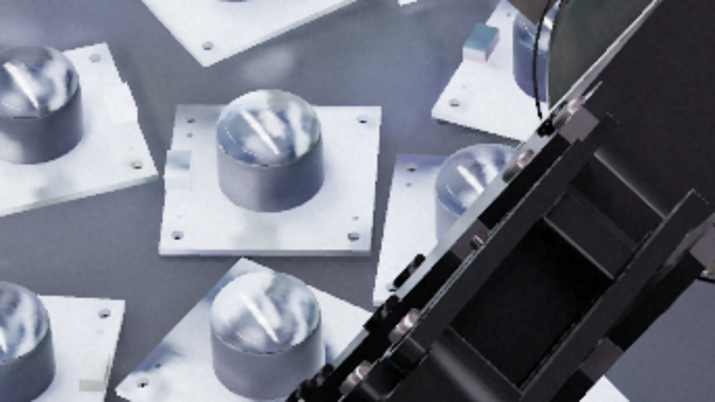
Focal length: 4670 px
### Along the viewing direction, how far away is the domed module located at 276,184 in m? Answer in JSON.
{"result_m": 0.911}

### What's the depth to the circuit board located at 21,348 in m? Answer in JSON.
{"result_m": 0.871}

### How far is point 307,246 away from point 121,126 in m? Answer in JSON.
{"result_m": 0.053}

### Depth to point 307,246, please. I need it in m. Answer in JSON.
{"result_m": 0.908}

